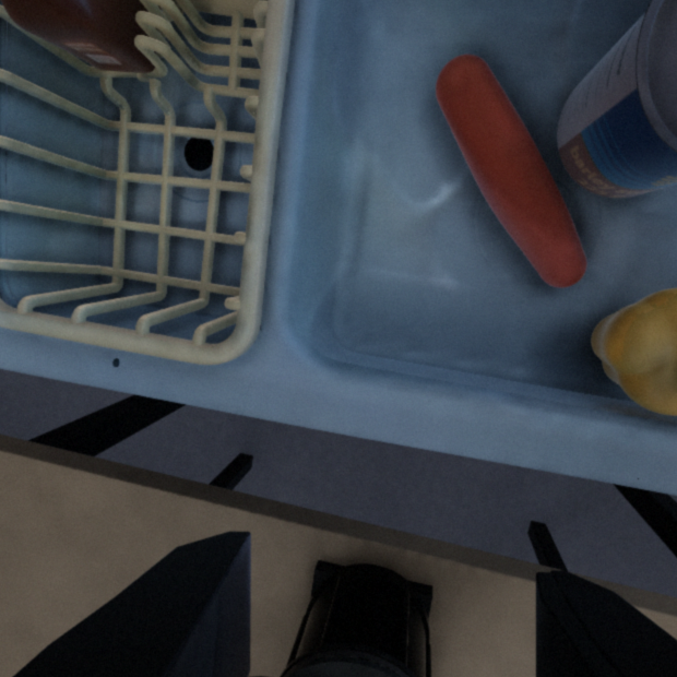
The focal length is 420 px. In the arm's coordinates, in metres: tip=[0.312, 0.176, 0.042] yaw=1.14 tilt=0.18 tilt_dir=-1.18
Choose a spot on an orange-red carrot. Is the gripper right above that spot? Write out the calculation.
Orange-red carrot: at (479, 97)
Where the gripper would land: (409, 427)
Offset right in the image ≈ 0.027 m
Offset up in the image ≈ 0.136 m
Image right, in the arm's axes = (cos(yaw), sin(yaw)) = (cos(1.14), sin(1.14)) = (0.418, 0.909)
Image up, in the arm's axes = (-sin(yaw), cos(yaw)) = (-0.909, 0.418)
Move = offset right × image right + offset up × image up = 0.027 × (0.418, 0.909) + 0.136 × (-0.909, 0.418) = (-0.112, 0.081) m
New position = tip + move = (0.312, 0.176) + (-0.112, 0.081) = (0.200, 0.257) m
Distance to move = √((-0.112)² + 0.081²) = 0.138 m
Lined up (within 0.02 m)? 0.138 ≥ 0.02, so no
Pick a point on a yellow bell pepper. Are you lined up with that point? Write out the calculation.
Yellow bell pepper: at (664, 340)
Where the gripper would land: (409, 427)
Offset right in the image ≈ 0.095 m
Offset up in the image ≈ 0.037 m
Image right, in the arm's axes = (cos(yaw), sin(yaw)) = (cos(1.14), sin(1.14)) = (0.418, 0.909)
Image up, in the arm's axes = (-sin(yaw), cos(yaw)) = (-0.909, 0.418)
Move = offset right × image right + offset up × image up = 0.095 × (0.418, 0.909) + 0.037 × (-0.909, 0.418) = (0.006, 0.102) m
New position = tip + move = (0.312, 0.176) + (0.006, 0.102) = (0.318, 0.278) m
Distance to move = √(0.006² + 0.102²) = 0.102 m
Lined up (within 0.02 m)? 0.102 ≥ 0.02, so no
